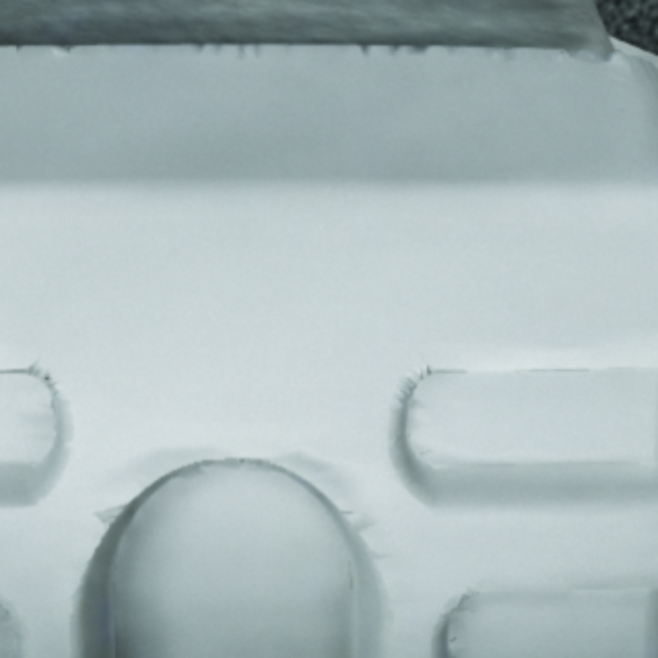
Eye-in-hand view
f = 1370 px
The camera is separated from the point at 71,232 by 77mm.
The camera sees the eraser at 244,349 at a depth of 77mm.
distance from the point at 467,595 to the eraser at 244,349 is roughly 19mm
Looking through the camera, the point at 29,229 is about 77mm away.
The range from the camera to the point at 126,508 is 78mm.
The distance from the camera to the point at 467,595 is 78mm.
